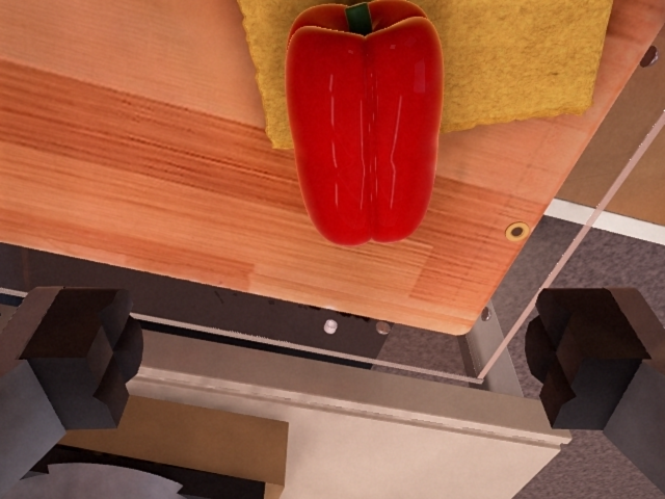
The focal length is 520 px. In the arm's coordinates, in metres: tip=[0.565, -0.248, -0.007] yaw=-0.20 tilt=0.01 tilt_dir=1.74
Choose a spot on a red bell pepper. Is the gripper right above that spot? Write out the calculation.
Red bell pepper: at (394, 52)
Going straight down, the gripper lands at: (334, 154)
Gap right in the image ≈ 0.015 m
Gap up in the image ≈ 0.027 m
Image right, in the arm's axes = (cos(yaw), sin(yaw)) = (cos(-0.20), sin(-0.20)) = (0.980, -0.199)
Image up, in the arm's axes = (-sin(yaw), cos(yaw)) = (0.199, 0.980)
Move = gap right · image right + gap up · image up = 0.015 · (0.980, -0.199) + 0.027 · (0.199, 0.980) = (0.020, 0.023) m
Goal = tip + move = (0.565, -0.248) + (0.020, 0.023) = (0.585, -0.225) m
Length of the move = √(0.020² + 0.023²) = 0.030 m
Lined up (within 0.02 m)? 0.030 ≥ 0.02, so no
